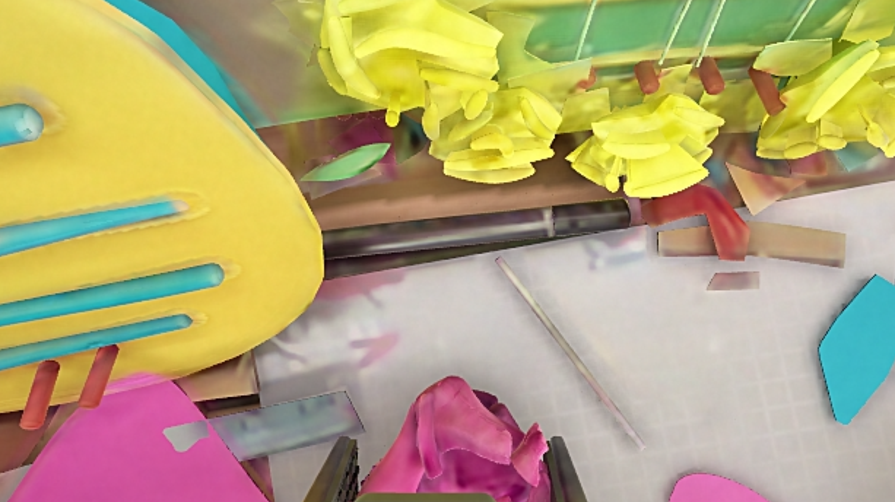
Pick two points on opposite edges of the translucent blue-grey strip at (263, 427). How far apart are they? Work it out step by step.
Real size ~ 1.9 cm
Edges: (259, 408), (269, 455)
Size in pixels = sqrt((269 - 259)**2 + (455 - 408)**2) = 48 px
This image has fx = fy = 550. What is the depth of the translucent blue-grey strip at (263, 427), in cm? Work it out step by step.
Distance from the camera = focal length * real size / size in pixels = 550 * 1.9 / 48 = 21.8 cm
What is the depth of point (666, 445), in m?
0.214
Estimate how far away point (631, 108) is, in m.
0.193
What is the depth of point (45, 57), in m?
0.099
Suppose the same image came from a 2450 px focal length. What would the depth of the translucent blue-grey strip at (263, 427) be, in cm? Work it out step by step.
Distance from the camera = focal length * real size / size in pixels = 2450 * 1.9 / 48 = 97.0 cm
